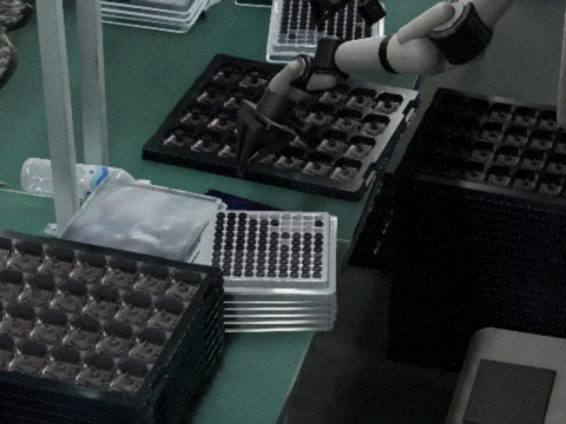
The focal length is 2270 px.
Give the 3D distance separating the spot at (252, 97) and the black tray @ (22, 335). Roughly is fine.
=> 3 feet.
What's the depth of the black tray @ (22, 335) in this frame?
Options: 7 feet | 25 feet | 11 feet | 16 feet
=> 11 feet
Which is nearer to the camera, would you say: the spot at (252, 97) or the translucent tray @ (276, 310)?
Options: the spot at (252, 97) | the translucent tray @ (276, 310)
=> the translucent tray @ (276, 310)
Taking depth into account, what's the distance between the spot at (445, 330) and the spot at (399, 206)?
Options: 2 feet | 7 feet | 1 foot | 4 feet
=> 1 foot
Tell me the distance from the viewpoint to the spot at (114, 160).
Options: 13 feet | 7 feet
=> 13 feet
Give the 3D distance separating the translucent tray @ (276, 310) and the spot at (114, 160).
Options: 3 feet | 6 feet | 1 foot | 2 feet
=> 2 feet
